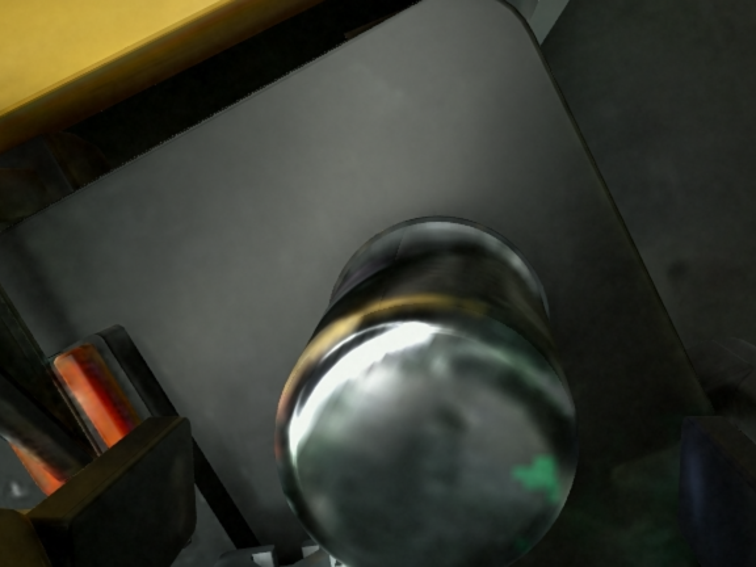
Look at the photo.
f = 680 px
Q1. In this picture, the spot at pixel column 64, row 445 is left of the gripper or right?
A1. left

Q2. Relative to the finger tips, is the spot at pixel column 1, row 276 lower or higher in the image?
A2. higher

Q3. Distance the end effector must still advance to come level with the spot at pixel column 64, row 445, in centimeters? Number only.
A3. 4.0

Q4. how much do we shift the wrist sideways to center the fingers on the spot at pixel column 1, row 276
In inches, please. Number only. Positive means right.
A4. -5.0

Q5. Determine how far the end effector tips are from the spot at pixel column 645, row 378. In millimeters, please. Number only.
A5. 91

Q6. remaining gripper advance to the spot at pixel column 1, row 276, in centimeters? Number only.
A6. 6.8

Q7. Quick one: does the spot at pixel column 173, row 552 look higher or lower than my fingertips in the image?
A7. lower

